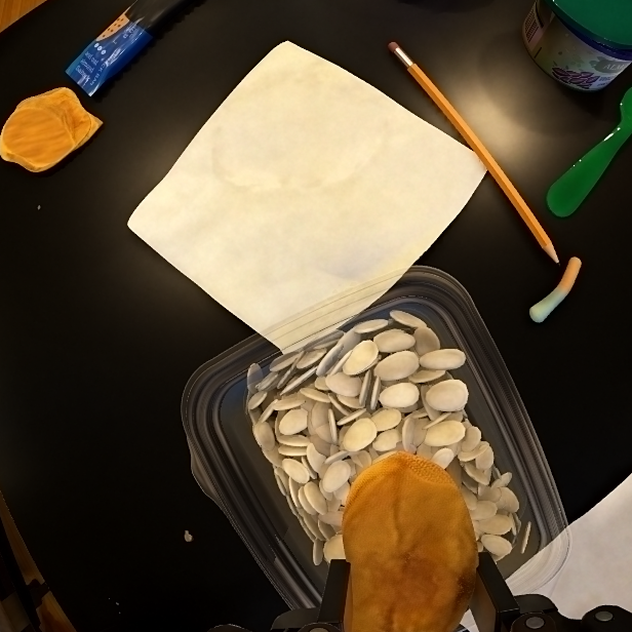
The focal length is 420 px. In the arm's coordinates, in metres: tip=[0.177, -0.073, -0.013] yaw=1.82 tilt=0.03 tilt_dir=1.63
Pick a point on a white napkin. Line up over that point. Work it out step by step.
White napkin: at (287, 219)
Going straight down, the gripper lands at: (386, 495)
Gap right in the picture ~ -0.057 m
Gap up in the picture ~ 0.151 m
Picture right, in the arm's axes = (cos(yaw), sin(yaw)) = (cos(1.82), sin(1.82)) = (-0.247, 0.969)
Picture up, in the arm's axes = (-sin(yaw), cos(yaw)) = (-0.969, -0.247)
Move = gap right * picture right + gap up * picture up = -0.057 * (-0.247, 0.969) + 0.151 * (-0.969, -0.247) = (-0.132, -0.093) m
New position = tip + move = (0.177, -0.073) + (-0.132, -0.093) = (0.045, -0.166) m
Distance to move = sqrt((-0.132)**2 + (-0.093)**2) = 0.161 m
Already lined up (within 0.02 m)? 0.161 >= 0.02, so no
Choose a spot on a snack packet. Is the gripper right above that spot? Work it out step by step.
Snack packet: at (151, 20)
Going straight down, the gripper lands at: (386, 495)
Gap right in the picture ~ -0.171 m
Gap up in the picture ~ 0.311 m
Picture right, in the arm's axes = (cos(yaw), sin(yaw)) = (cos(1.82), sin(1.82)) = (-0.247, 0.969)
Picture up, in the arm's axes = (-sin(yaw), cos(yaw)) = (-0.969, -0.247)
Move = gap right * picture right + gap up * picture up = -0.171 * (-0.247, 0.969) + 0.311 * (-0.969, -0.247) = (-0.259, -0.243) m
New position = tip + move = (0.177, -0.073) + (-0.259, -0.243) = (-0.082, -0.316) m
Distance to move = sqrt((-0.259)**2 + (-0.243)**2) = 0.355 m
Lined up (within 0.02 m)? 0.355 >= 0.02, so no
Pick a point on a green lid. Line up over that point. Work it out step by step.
Green lid: at (618, 16)
Going straight down, the gripper lands at: (386, 495)
Gap right in the picture ~ 0.153 m
Gap up in the picture ~ 0.283 m
Picture right, in the arm's axes = (cos(yaw), sin(yaw)) = (cos(1.82), sin(1.82)) = (-0.247, 0.969)
Picture up, in the arm's axes = (-sin(yaw), cos(yaw)) = (-0.969, -0.247)
Move = gap right * picture right + gap up * picture up = 0.153 * (-0.247, 0.969) + 0.283 * (-0.969, -0.247) = (-0.312, 0.078) m
New position = tip + move = (0.177, -0.073) + (-0.312, 0.078) = (-0.135, 0.005) m
Distance to move = sqrt((-0.312)**2 + 0.078**2) = 0.322 m
Already lined up (within 0.02 m)? 0.322 >= 0.02, so no
